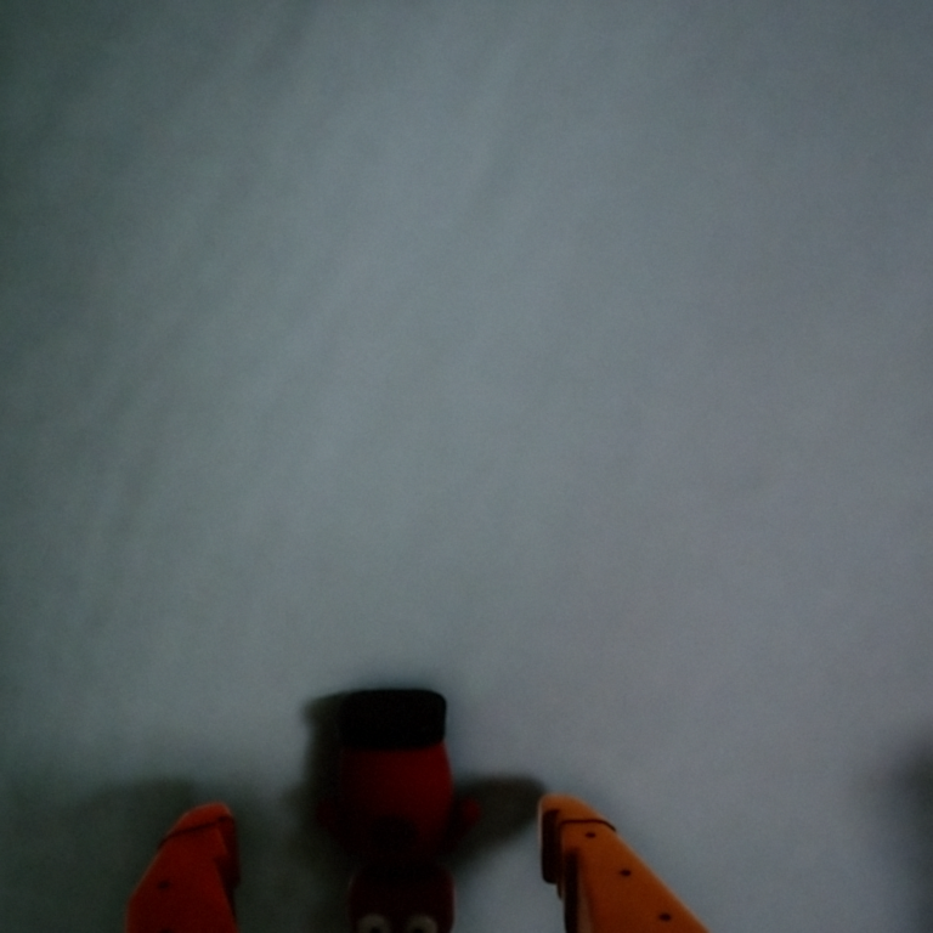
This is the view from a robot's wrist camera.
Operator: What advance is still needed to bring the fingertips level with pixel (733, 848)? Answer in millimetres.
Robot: 6 millimetres.
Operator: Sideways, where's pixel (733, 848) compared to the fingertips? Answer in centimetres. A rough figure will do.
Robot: Right 5 centimetres.
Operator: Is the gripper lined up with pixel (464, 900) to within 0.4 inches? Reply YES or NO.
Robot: NO.
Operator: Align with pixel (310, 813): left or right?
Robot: Left.
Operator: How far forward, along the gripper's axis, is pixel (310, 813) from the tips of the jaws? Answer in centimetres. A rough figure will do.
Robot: 1 centimetre.
